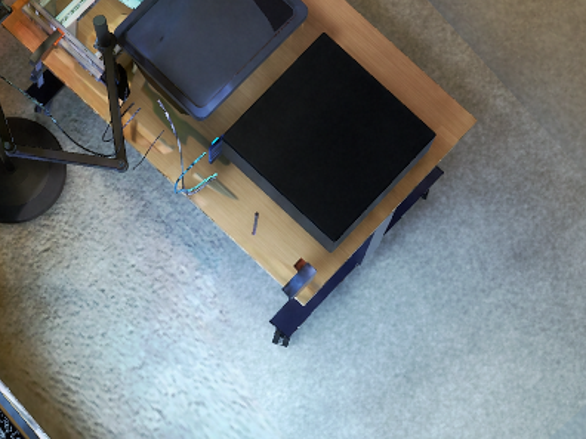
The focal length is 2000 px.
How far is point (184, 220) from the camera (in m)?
5.349
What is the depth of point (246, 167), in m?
4.531
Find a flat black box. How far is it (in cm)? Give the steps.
Pixel: (301, 142)
Opposite edges: (271, 199), (379, 81)
Apparent size = sqrt((379 - 271)^2 + (199 - 81)^2) = 160 px
Physical size: about 36.4 cm
Depth = focal length * physical size / apparent size = 2000 * 36.4 / 160 = 455.0 cm
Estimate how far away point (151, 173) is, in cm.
537.2
